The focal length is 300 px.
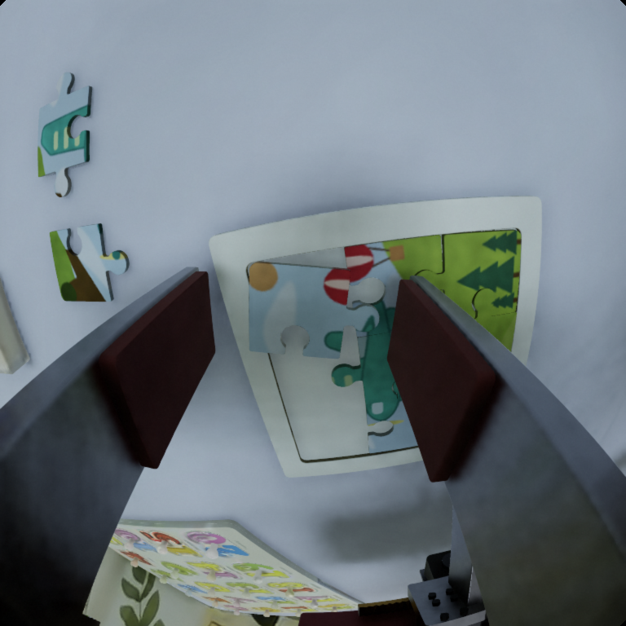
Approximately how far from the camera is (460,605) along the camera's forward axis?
6.9 centimetres

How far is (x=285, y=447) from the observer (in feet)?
0.375

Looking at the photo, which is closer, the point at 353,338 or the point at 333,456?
the point at 353,338

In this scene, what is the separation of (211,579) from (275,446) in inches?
7.94

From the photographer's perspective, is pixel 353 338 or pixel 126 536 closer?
pixel 353 338

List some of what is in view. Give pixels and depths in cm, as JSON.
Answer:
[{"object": "number peg puzzle board", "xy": [281, 564], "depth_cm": 17.0}]

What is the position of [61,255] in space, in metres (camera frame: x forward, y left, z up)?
(0.085, 0.095, 0.022)

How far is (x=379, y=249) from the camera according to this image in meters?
0.082

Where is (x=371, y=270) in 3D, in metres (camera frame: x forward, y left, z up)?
(0.084, -0.017, 0.012)

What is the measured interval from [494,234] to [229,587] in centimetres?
36.7

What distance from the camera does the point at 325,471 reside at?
0.120 meters

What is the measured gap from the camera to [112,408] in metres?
0.036

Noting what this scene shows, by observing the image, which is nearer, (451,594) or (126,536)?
(451,594)

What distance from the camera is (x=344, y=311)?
8.7 cm

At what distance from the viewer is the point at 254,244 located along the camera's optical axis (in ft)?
0.270

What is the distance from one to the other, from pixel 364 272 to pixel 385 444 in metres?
0.072

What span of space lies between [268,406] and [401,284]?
0.065 metres

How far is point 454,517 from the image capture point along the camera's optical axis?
10.0 centimetres
